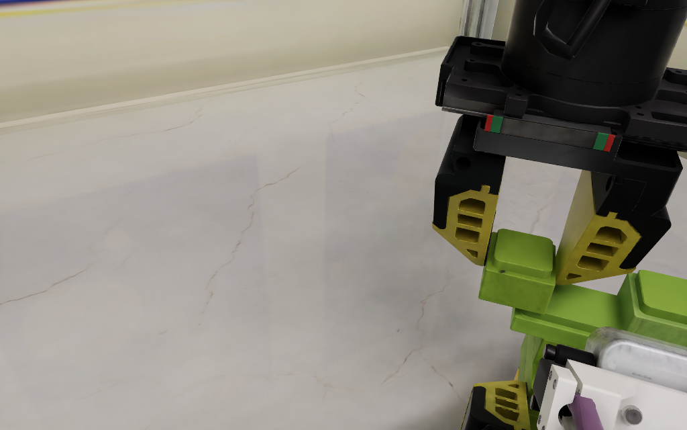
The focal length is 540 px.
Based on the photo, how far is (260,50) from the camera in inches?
29.85

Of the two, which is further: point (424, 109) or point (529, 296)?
point (424, 109)

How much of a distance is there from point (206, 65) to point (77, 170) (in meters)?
0.253

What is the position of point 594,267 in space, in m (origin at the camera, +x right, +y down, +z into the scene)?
(0.111, 0.023, 0.237)

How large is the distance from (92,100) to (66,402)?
0.455 metres

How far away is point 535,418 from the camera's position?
0.273 metres

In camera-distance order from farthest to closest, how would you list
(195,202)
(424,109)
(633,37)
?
(424,109) → (195,202) → (633,37)

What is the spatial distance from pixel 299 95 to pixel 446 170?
539 mm

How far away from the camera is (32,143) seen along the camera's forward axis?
59.3cm

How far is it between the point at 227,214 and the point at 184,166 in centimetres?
10.2

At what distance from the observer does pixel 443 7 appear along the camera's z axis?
2.897 feet

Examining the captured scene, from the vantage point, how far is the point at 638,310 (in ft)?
0.793

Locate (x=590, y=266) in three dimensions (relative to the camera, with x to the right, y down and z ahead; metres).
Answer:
(0.109, 0.023, 0.237)

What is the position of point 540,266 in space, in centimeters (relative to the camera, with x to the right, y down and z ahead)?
(9.1, 2.4, 24.7)

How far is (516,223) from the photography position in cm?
50.6

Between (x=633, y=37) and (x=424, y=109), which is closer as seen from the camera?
(x=633, y=37)

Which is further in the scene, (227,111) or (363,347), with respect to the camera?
(227,111)

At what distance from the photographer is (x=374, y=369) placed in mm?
363

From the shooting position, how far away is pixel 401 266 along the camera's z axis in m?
0.450

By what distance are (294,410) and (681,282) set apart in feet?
0.740

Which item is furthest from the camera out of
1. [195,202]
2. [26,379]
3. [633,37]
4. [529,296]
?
[195,202]

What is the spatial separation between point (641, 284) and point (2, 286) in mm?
433

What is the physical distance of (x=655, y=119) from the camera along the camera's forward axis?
177 mm
